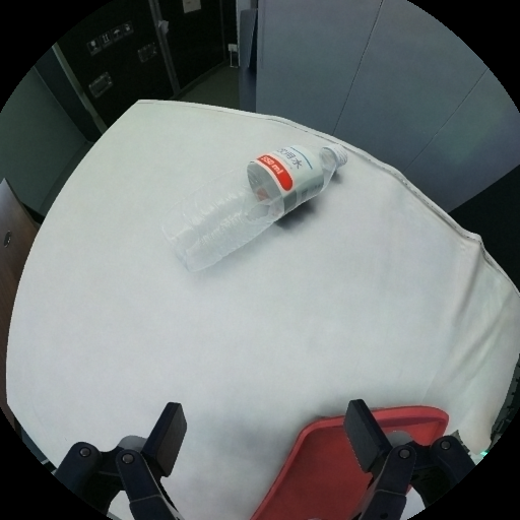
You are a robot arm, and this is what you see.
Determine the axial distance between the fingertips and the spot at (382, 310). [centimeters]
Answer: roughly 11.2 centimeters
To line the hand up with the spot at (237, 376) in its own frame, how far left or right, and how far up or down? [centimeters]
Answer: 2.6 centimeters to the left / 4.4 centimeters down
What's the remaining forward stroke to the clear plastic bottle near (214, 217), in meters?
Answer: roughly 0.072 meters
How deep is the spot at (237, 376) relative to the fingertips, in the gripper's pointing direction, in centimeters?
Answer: roughly 8.8 centimeters
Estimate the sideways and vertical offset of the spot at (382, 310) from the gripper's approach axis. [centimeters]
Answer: 14.1 centimeters to the right / 1.4 centimeters up
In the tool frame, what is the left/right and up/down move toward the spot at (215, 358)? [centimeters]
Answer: 4.8 centimeters to the left / 2.6 centimeters down
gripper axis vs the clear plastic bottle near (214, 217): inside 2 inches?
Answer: no
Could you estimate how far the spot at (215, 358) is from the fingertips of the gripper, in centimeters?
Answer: roughly 10.9 centimeters
